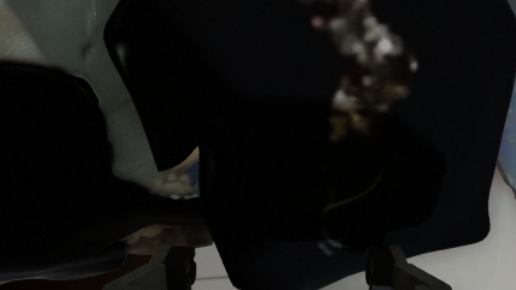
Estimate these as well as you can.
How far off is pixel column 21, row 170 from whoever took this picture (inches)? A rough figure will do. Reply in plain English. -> The distance between the lens and pixel column 21, row 170 is 9 inches.
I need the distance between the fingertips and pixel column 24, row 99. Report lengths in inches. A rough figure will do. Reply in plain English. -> The gap from the gripper tips to pixel column 24, row 99 is around 7 inches.
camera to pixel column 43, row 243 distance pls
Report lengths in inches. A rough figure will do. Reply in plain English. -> The distance from the camera to pixel column 43, row 243 is 12 inches.
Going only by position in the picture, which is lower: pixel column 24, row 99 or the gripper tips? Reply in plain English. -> In the picture, the gripper tips appear lower than pixel column 24, row 99.
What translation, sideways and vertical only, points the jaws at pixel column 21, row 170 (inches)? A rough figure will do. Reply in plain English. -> The in-plane displacement between the gripper axis and pixel column 21, row 170 amounts to 6 inches to the left and 1 inch up.
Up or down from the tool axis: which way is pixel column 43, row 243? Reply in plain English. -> For pointing at pixel column 43, row 243, the required vertical shift in the gripper frame is down.
